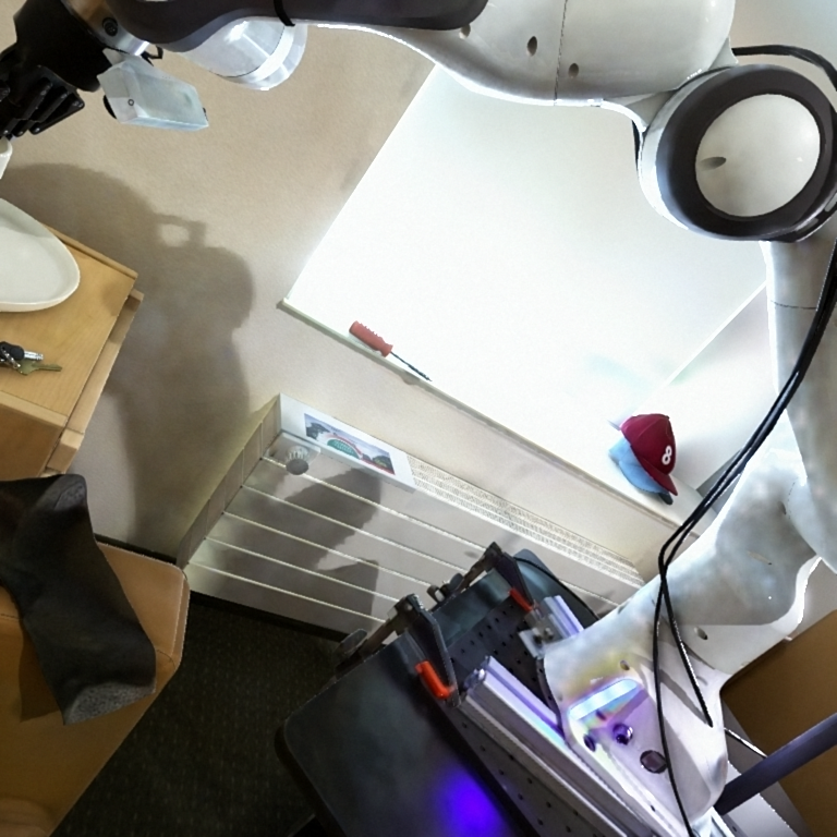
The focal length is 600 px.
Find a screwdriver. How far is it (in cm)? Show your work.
Location: (360, 334)
Edges: (352, 324), (431, 381)
Apparent span = sqrt((431 - 352)^2 + (381 - 324)^2) = 97 px
Real span: about 18.6 cm
Distance from the camera = focal length * real span / apparent span = 600 * 18.6 / 97 = 115.1 cm
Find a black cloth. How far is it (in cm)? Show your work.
Location: (117, 668)
Edges: (21, 478), (117, 709)
Apparent span = sqrt((117 - 21)^2 + (709 - 478)^2) = 250 px
Real span: about 19.9 cm
Distance from the camera = focal length * real span / apparent span = 600 * 19.9 / 250 = 47.8 cm
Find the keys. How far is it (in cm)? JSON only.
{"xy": [12, 360], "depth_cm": 56.9}
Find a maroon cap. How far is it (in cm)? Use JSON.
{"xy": [659, 452], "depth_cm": 160.7}
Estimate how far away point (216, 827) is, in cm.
108.9
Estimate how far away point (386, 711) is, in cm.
54.6
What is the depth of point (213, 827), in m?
1.086
